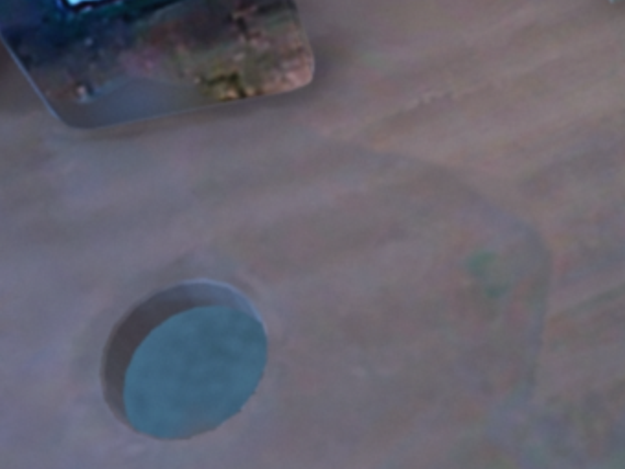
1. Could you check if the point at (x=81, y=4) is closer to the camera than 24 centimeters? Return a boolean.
false
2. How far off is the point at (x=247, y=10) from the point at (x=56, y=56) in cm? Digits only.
5.9
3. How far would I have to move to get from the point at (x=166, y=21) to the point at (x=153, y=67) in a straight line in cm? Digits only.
2.0
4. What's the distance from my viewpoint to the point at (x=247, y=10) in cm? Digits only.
30.4
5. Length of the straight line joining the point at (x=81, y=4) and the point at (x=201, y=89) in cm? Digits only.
4.5
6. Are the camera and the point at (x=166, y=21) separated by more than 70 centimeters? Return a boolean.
false
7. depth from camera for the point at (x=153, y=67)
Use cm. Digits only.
32.1
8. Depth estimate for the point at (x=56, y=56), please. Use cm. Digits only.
31.4
